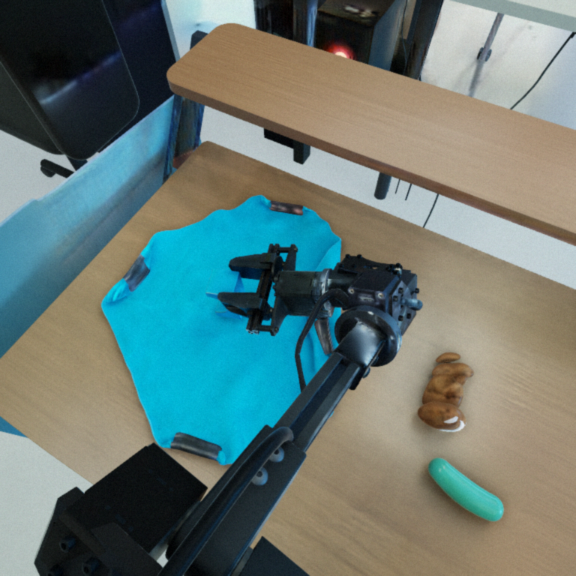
From where the picture was taken, the green toy cucumber at (469, 499) is about 353 mm away.
The distance of the surface at (321, 431) from the green toy cucumber at (469, 499) is about 145 mm.
The surface at (248, 312) lies at roughly 377 mm from the camera.
Comparing the surface at (529, 338) and the surface at (295, 207), the more distant object is the surface at (295, 207).
The camera depth at the surface at (226, 446) is 392 mm.
